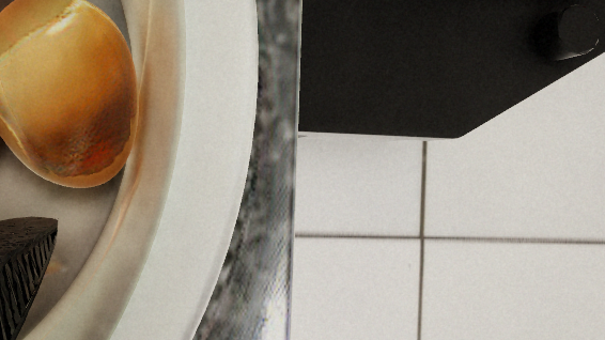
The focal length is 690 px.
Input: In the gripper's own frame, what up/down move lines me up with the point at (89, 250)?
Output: down by 4.9 cm
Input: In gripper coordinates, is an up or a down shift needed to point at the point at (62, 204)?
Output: down
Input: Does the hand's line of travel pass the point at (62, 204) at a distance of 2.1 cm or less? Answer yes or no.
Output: no
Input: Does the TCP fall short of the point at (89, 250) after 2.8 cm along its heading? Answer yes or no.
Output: no
